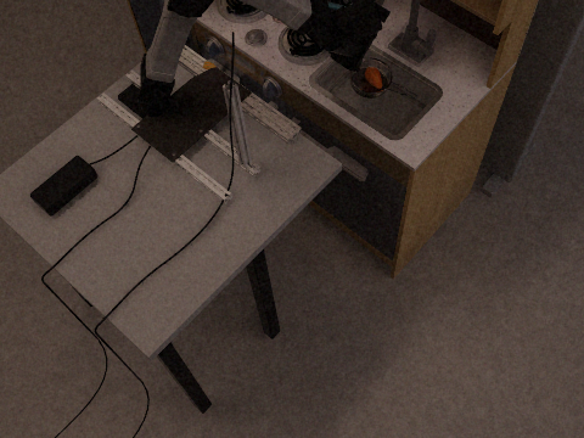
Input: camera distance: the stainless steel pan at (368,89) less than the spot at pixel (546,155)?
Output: yes
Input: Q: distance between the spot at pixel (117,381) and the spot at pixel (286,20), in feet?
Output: 3.6 ft
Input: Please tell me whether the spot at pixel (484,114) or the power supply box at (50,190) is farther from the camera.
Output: the spot at pixel (484,114)
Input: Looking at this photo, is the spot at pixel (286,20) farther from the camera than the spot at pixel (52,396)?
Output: no
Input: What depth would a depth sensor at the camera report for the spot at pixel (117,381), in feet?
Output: 6.2 ft
